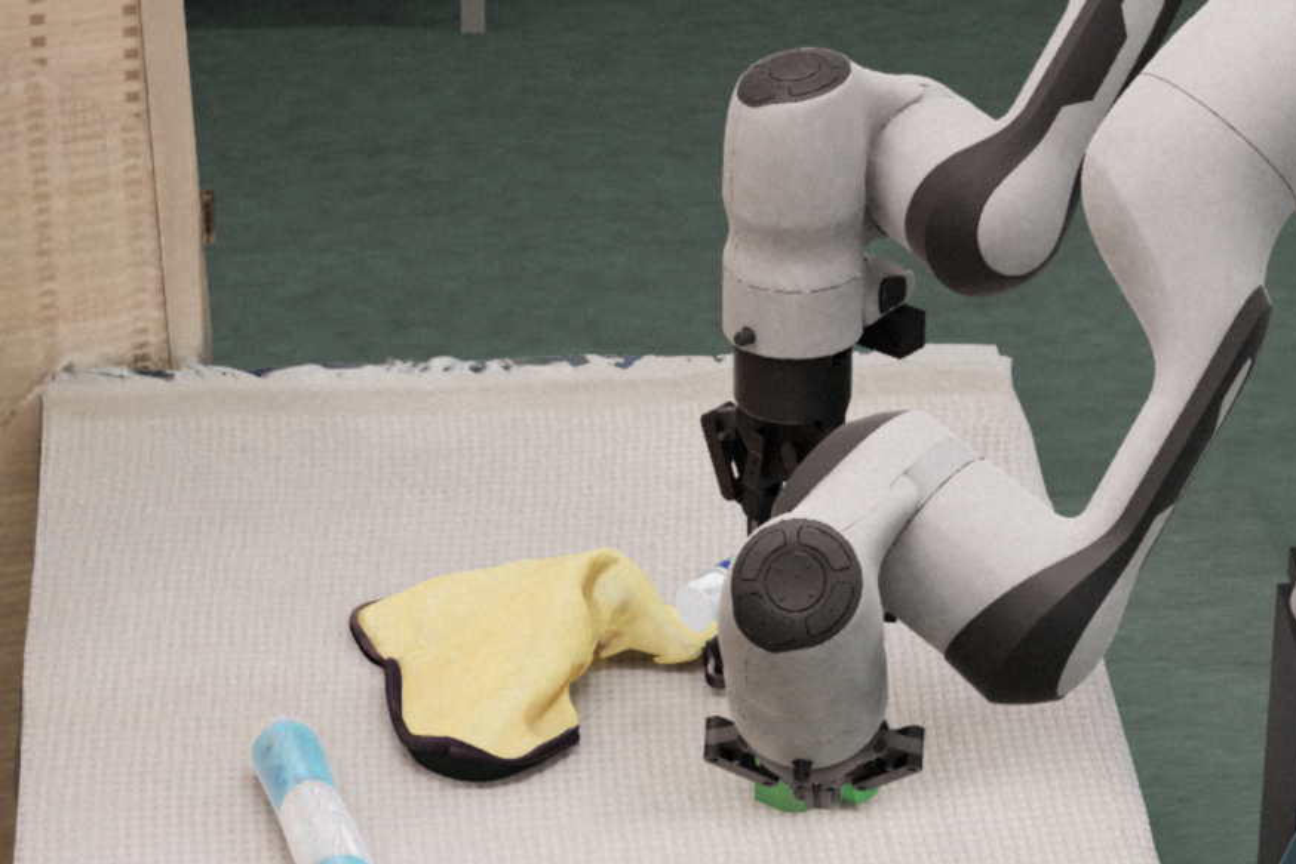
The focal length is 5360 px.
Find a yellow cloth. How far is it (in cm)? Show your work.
Pixel: (438, 635)
Opposite edges: (388, 709), (661, 600)
Size in pixels = √((661 - 388)² + (709 - 600)²) = 294 px
Physical size ≈ 20.1 cm
Depth = focal length · physical size / size in pixels = 5360 · 20.1 / 294 = 366.4 cm
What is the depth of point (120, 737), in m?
3.557
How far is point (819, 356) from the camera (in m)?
3.332
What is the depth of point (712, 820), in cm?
348.9
